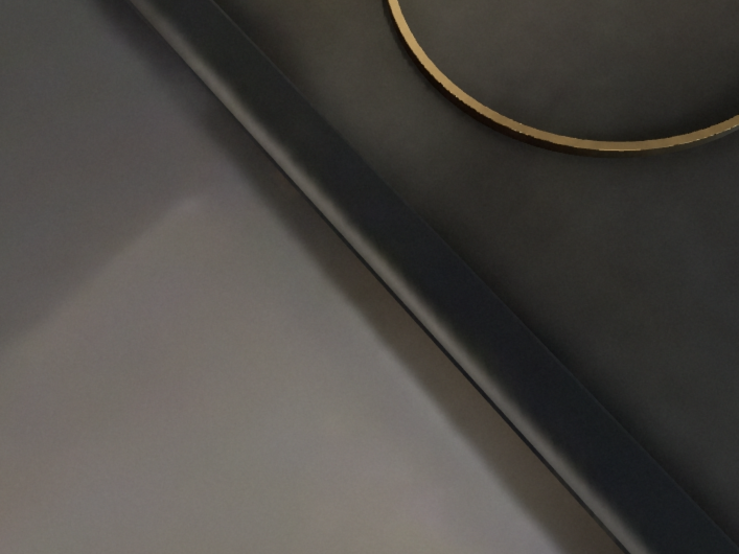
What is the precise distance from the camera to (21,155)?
0.100 meters

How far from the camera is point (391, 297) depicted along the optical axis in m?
0.091

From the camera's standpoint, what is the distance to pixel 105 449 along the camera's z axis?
86 millimetres

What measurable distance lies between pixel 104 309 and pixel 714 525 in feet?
0.303

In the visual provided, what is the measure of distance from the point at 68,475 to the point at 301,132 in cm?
6.7

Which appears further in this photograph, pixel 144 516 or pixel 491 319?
pixel 491 319

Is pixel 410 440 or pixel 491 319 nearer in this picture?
pixel 410 440

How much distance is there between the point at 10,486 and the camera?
3.36 inches

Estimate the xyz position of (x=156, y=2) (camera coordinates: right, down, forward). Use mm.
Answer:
(-40, -51, 125)

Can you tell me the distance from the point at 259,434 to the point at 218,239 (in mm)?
28

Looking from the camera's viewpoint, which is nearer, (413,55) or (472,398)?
(472,398)

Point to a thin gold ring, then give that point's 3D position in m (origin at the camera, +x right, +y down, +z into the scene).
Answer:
[488, 117], at (0.022, -0.029, 0.126)

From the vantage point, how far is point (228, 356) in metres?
0.089

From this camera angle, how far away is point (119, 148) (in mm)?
99

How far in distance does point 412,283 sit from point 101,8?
66mm

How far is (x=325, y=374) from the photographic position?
0.088 meters

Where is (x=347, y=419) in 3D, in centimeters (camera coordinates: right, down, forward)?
(-0.3, 1.9, 8.6)

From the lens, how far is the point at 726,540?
0.312 feet
